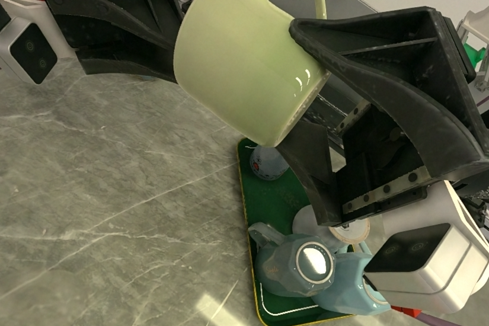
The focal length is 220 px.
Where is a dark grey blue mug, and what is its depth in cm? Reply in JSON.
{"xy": [310, 271], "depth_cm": 25.8}
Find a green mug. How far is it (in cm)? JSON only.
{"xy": [239, 84], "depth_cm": 14.4}
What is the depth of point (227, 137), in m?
0.436
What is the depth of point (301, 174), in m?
0.213
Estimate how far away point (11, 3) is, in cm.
19.1
